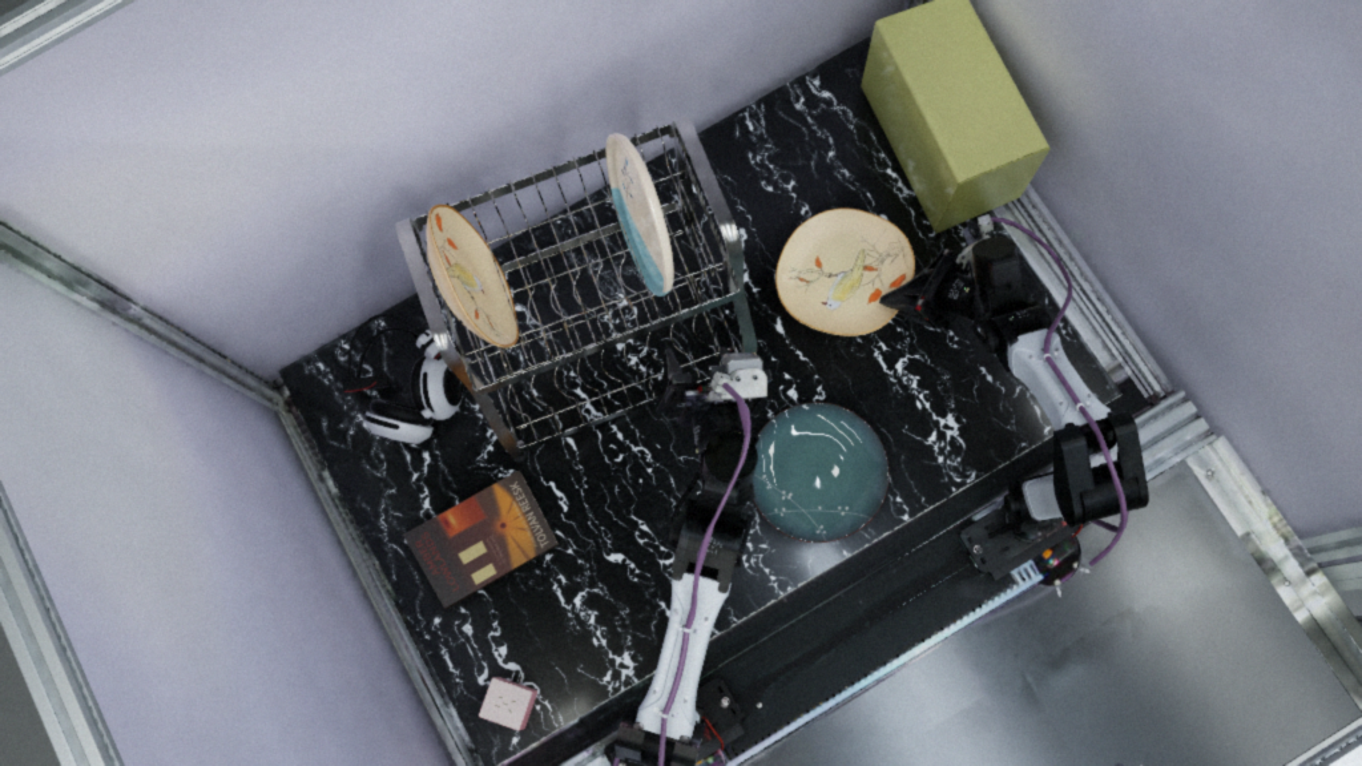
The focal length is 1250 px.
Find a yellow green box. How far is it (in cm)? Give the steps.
Position in the image: (954, 83)
Edge pixels: (901, 12), (1000, 206)
Span in the image = sqrt((1000 - 901)^2 + (206 - 12)^2) = 218 px
Real span ≈ 33.6 cm
Depth = focal length * real span / span in the image = 1250 * 33.6 / 218 = 192.7 cm
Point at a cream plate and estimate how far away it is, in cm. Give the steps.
Position in the image: (850, 281)
Edge pixels: (818, 330), (870, 212)
Span in the image = sqrt((870 - 818)^2 + (330 - 212)^2) = 129 px
Real span ≈ 19.7 cm
Depth = focal length * real span / span in the image = 1250 * 19.7 / 129 = 190.9 cm
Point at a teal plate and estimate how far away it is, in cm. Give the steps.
Position in the image: (797, 474)
Edge pixels: (821, 401), (821, 542)
Span in the image = 542 - 401 = 141 px
Real span ≈ 21.2 cm
Depth = focal length * real span / span in the image = 1250 * 21.2 / 141 = 187.9 cm
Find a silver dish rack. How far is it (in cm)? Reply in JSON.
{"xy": [410, 229], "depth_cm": 157.6}
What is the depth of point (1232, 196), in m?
1.544
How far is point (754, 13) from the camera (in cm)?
182.3
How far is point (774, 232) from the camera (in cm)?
199.0
